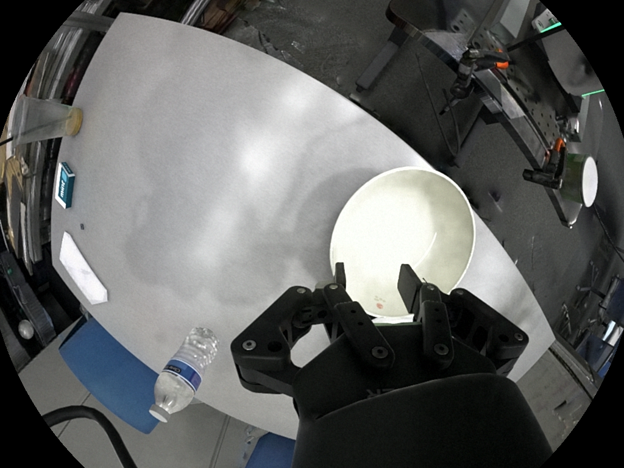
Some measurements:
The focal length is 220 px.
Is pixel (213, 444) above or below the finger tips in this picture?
below
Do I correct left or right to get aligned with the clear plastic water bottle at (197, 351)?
left
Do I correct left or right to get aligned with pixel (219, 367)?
left
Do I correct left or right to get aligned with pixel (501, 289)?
right
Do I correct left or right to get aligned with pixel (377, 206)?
right
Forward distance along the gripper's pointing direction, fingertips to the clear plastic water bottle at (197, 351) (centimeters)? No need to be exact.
5 cm
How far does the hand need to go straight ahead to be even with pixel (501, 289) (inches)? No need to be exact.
6 in
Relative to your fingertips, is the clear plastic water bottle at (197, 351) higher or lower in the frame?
lower
